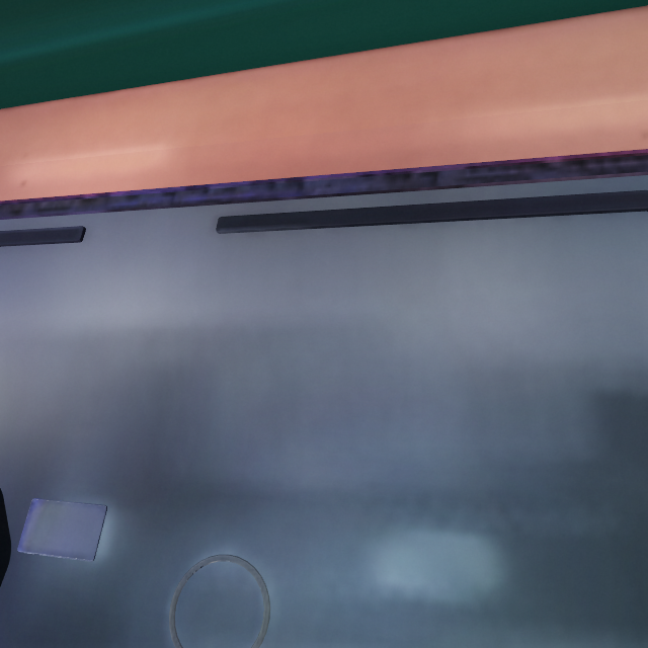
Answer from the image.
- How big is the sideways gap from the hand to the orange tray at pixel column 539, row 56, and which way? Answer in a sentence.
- The off-center distance of the orange tray from the gripper centerline is 4.9 centimetres to the right.
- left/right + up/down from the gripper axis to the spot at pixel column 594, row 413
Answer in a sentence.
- The in-plane displacement from the gripper axis to the spot at pixel column 594, row 413 amounts to 4.7 centimetres to the right and 1.5 centimetres down.
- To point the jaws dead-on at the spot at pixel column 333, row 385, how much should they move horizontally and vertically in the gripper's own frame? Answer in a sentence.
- Aligning the claw with the spot at pixel column 333, row 385 in the gripper frame takes 0.5 centimetres to the left and 1.8 centimetres down.
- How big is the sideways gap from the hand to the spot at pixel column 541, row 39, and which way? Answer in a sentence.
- The off-center distance of the spot at pixel column 541, row 39 from the gripper centerline is 5.0 centimetres to the right.
